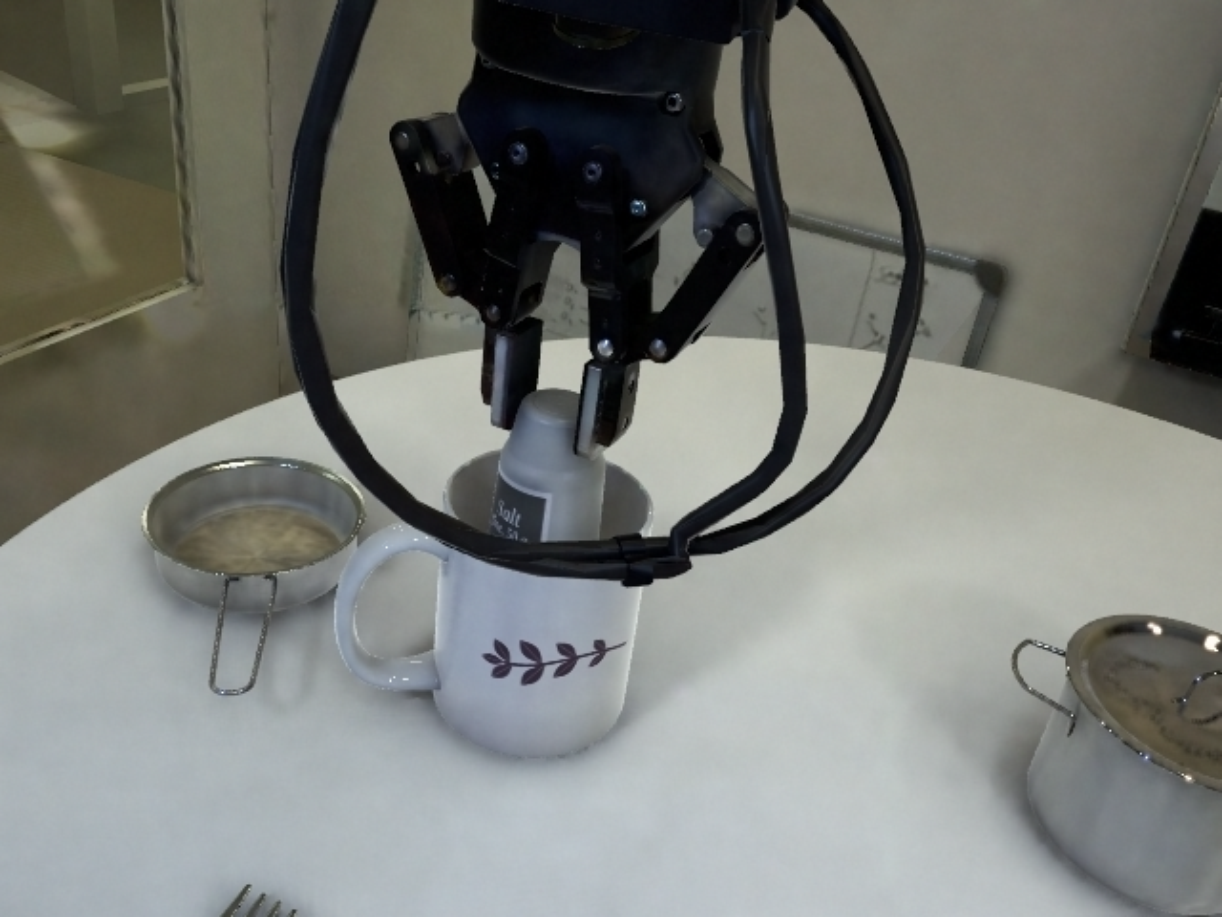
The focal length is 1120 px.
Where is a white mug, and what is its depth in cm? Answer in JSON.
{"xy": [512, 679], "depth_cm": 42.1}
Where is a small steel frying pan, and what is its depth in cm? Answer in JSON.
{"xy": [306, 541], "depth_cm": 54.7}
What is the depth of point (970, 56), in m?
1.38
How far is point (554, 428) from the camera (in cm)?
38.4
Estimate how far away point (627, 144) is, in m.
0.33
